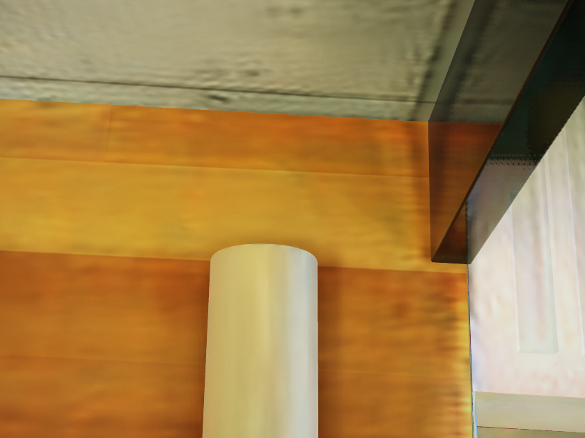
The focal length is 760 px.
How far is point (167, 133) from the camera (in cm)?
23.5
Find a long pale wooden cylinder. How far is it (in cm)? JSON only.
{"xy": [264, 364], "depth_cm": 18.1}
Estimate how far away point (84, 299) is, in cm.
21.7
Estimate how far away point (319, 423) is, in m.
0.205
